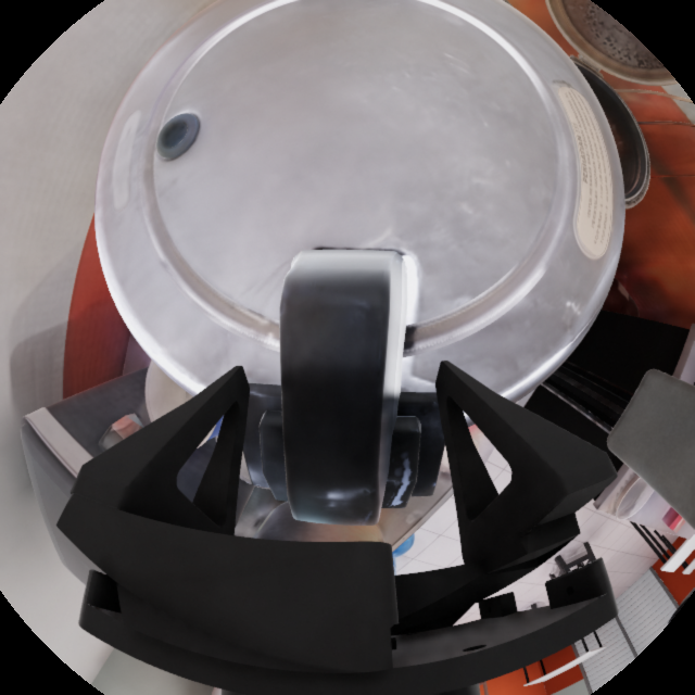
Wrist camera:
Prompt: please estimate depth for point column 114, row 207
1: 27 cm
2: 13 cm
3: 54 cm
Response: 2

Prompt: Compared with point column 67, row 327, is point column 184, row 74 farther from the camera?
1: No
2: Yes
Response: 1

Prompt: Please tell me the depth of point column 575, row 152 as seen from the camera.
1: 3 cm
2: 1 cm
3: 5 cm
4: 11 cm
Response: 4

